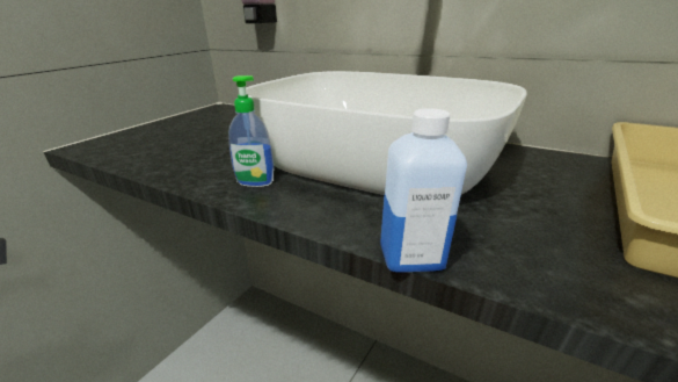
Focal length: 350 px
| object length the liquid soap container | 14.3 centimetres |
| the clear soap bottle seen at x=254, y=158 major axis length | 11.4 centimetres |
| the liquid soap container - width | 7.9 centimetres |
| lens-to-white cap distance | 31.3 centimetres |
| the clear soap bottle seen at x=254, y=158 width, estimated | 6.7 centimetres |
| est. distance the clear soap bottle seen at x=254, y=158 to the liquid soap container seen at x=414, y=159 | 31.2 centimetres |
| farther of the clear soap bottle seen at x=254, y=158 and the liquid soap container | the clear soap bottle |
